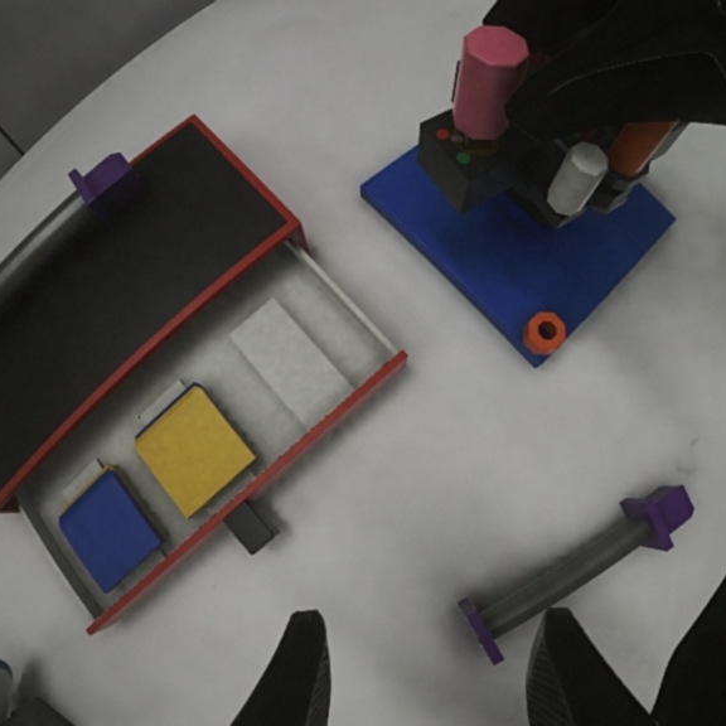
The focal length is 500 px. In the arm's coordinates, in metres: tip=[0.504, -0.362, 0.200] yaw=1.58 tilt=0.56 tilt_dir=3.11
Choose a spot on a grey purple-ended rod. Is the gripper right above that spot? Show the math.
Grey purple-ended rod: pixel (4, 289)
Spot straight below the gripper: (400, 542)
Gap right in the picture ~ -0.212 m
Gap up in the picture ~ 0.118 m
Picture right, in the arm's axes = (cos(yaw), sin(yaw)) = (cos(1.58), sin(1.58)) = (-0.009, 1.000)
Picture up, in the arm's axes = (-sin(yaw), cos(yaw)) = (-1.000, -0.009)
Move = gap right * picture right + gap up * picture up = -0.212 * (-0.009, 1.000) + 0.118 * (-1.000, -0.009) = (-0.116, -0.213) m
New position = tip + move = (0.504, -0.362) + (-0.116, -0.213) = (0.388, -0.575) m
Distance to move = sqrt((-0.116)**2 + (-0.213)**2) = 0.243 m
Lined up (within 0.02 m)? 0.243 >= 0.02, so no
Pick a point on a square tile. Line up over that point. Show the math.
Square tile: pixel (103, 551)
Spot straight below the gripper: (400, 542)
Gap right in the picture ~ -0.156 m
Gap up in the picture ~ -0.014 m
Picture right, in the arm's axes = (cos(yaw), sin(yaw)) = (cos(1.58), sin(1.58)) = (-0.009, 1.000)
Picture up, in the arm's axes = (-sin(yaw), cos(yaw)) = (-1.000, -0.009)
Move = gap right * picture right + gap up * picture up = -0.156 * (-0.009, 1.000) + (-0.014) * (-1.000, -0.009) = (0.015, -0.156) m
New position = tip + move = (0.504, -0.362) + (0.015, -0.156) = (0.519, -0.518) m
Distance to move = sqrt(0.015**2 + (-0.156)**2) = 0.157 m
Lined up to begin with (within 0.02 m)? 0.157 >= 0.02, so no
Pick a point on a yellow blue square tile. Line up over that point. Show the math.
Yellow blue square tile: pixel (175, 450)
Spot straight below the gripper: (400, 542)
Gap right in the picture ~ -0.115 m
Gap up in the picture ~ 0.044 m
Picture right, in the arm's axes = (cos(yaw), sin(yaw)) = (cos(1.58), sin(1.58)) = (-0.009, 1.000)
Picture up, in the arm's axes = (-sin(yaw), cos(yaw)) = (-1.000, -0.009)
Move = gap right * picture right + gap up * picture up = -0.115 * (-0.009, 1.000) + 0.044 * (-1.000, -0.009) = (-0.043, -0.115) m
New position = tip + move = (0.504, -0.362) + (-0.043, -0.115) = (0.461, -0.477) m
Distance to move = sqrt((-0.043)**2 + (-0.115)**2) = 0.123 m
Lined up to begin with (within 0.02 m)? 0.123 >= 0.02, so no
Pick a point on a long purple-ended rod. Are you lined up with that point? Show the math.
Long purple-ended rod: pixel (652, 509)
Spot straight below the gripper: (400, 542)
Gap right in the picture ~ 0.127 m
Gap up in the picture ~ 0.013 m
Picture right, in the arm's axes = (cos(yaw), sin(yaw)) = (cos(1.58), sin(1.58)) = (-0.009, 1.000)
Picture up, in the arm's axes = (-sin(yaw), cos(yaw)) = (-1.000, -0.009)
Move = gap right * picture right + gap up * picture up = 0.127 * (-0.009, 1.000) + 0.013 * (-1.000, -0.009) = (-0.014, 0.127) m
New position = tip + move = (0.504, -0.362) + (-0.014, 0.127) = (0.490, -0.235) m
Distance to move = sqrt((-0.014)**2 + 0.127**2) = 0.128 m
Lined up (within 0.02 m)? 0.128 >= 0.02, so no
